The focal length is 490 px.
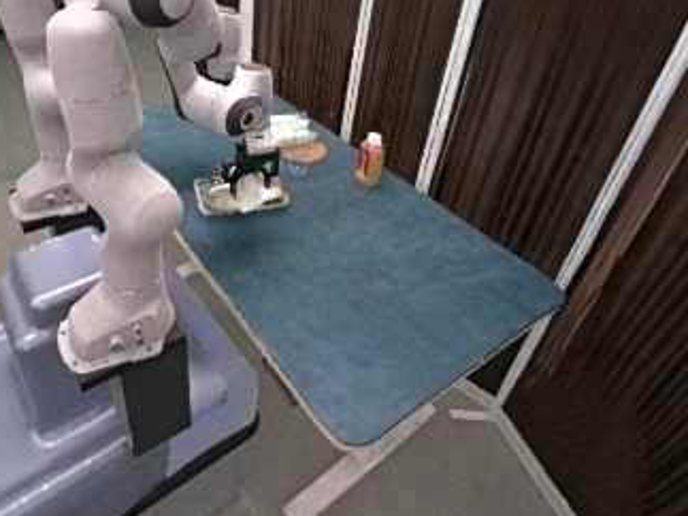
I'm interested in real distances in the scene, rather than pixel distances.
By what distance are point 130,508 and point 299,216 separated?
2.753 feet

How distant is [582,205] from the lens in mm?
1339

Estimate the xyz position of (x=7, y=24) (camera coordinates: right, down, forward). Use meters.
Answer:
(-0.703, -0.482, 0.874)

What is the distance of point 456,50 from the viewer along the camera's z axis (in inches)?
49.26

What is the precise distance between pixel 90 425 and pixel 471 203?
3.856 feet

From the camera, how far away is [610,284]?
1.422 m

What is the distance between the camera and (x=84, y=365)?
2.954 ft

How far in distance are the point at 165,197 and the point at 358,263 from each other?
2.051 feet

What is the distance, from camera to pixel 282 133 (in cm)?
155.8

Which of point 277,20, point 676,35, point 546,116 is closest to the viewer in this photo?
point 676,35

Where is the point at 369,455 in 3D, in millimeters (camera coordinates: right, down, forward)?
(55, 555, 1612)

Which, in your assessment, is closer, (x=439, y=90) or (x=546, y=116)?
(x=546, y=116)

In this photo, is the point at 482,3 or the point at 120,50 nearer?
the point at 120,50

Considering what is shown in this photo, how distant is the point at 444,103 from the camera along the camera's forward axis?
1.350m

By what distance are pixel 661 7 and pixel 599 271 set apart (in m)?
0.656

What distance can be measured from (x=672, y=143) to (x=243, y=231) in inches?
38.92

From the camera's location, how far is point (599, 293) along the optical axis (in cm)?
145.1

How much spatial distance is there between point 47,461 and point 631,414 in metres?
1.454

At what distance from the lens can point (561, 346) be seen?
1.611m

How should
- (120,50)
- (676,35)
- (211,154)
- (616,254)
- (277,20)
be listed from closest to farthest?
1. (120,50)
2. (676,35)
3. (616,254)
4. (211,154)
5. (277,20)

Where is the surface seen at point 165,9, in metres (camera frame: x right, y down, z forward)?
(-0.231, -0.320, 0.564)

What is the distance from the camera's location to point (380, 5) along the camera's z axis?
152.0cm
